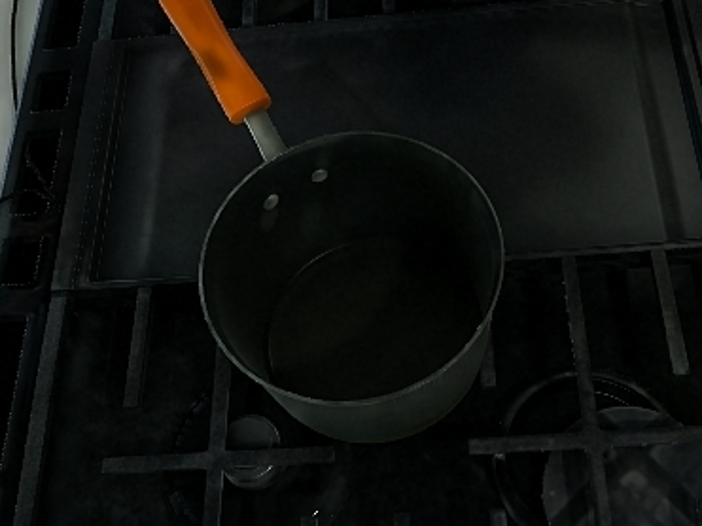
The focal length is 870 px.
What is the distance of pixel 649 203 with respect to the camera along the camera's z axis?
0.59 meters

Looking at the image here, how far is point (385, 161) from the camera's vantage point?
1.721 feet

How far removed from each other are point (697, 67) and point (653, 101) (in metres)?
0.04

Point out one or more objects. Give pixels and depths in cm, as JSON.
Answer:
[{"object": "pot", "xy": [379, 343], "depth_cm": 56.4}]

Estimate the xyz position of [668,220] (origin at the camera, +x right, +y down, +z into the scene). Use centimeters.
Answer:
(21.8, -2.9, 58.4)

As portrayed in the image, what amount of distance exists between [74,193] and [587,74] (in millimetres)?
397

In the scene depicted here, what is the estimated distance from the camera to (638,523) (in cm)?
51.5

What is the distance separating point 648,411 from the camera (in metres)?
0.55

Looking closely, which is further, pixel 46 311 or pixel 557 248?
pixel 46 311

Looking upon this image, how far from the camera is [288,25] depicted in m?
0.71

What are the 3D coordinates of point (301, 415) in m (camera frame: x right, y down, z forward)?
(-0.028, 0.087, 0.496)

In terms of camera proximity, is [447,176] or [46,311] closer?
[447,176]

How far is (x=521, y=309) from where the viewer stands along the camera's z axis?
0.62 meters

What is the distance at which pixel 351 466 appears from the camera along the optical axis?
22.95 inches

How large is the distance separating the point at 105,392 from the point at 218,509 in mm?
153

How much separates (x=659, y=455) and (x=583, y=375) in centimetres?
6.8

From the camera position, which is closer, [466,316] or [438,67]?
[466,316]

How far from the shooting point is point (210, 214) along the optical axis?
639 mm
